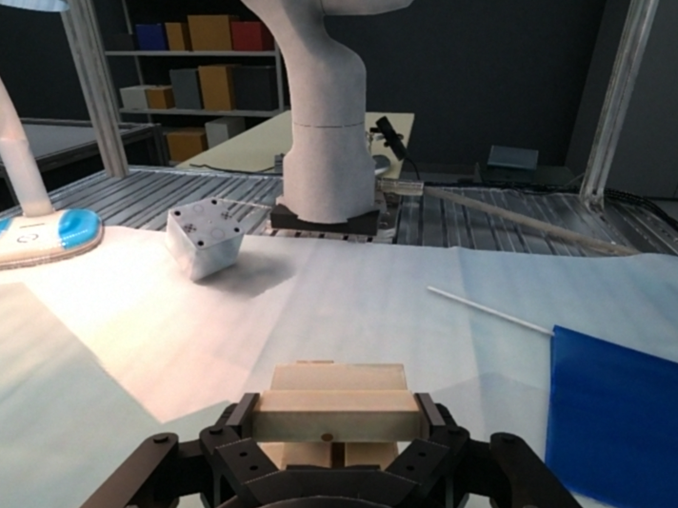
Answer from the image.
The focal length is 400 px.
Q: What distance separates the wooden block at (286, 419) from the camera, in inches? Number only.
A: 7.1
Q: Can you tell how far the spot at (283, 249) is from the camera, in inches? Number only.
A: 24.5
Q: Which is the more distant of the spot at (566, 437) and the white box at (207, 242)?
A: white box at (207, 242)
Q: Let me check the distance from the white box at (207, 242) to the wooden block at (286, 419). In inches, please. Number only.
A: 14.3
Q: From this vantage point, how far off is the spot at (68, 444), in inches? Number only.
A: 12.9
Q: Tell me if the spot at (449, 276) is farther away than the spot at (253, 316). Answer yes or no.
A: Yes
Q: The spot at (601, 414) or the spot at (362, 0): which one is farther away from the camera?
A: spot at (362, 0)
